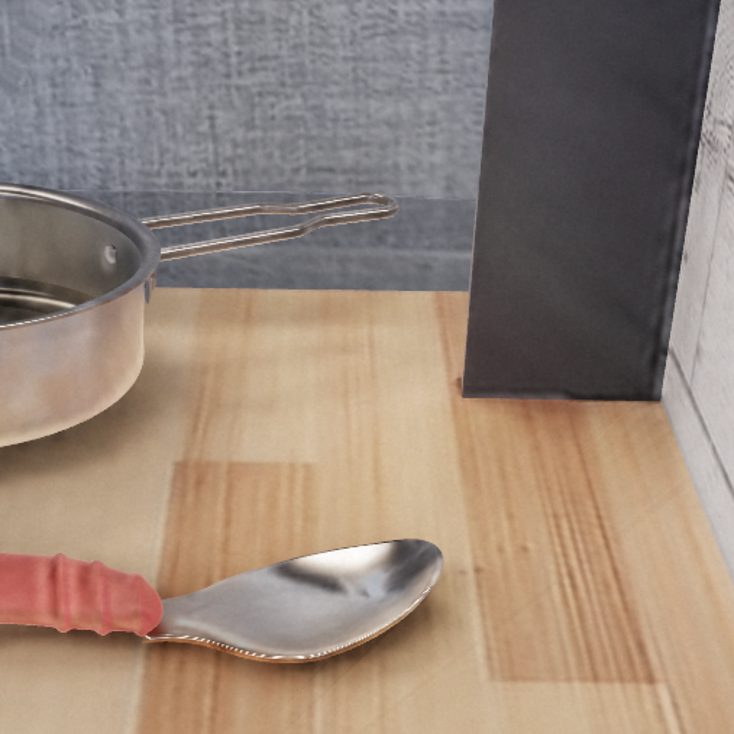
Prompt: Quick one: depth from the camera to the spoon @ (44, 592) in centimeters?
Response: 27.3

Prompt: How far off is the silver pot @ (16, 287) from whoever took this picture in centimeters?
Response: 39.0

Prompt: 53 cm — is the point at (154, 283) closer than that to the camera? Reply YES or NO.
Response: YES

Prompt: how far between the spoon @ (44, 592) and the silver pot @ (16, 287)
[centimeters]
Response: 13.4

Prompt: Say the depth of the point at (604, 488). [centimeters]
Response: 33.9

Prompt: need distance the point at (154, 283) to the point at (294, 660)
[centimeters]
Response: 11.1

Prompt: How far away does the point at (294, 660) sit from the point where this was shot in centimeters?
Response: 27.6

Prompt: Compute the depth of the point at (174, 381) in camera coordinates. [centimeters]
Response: 37.5

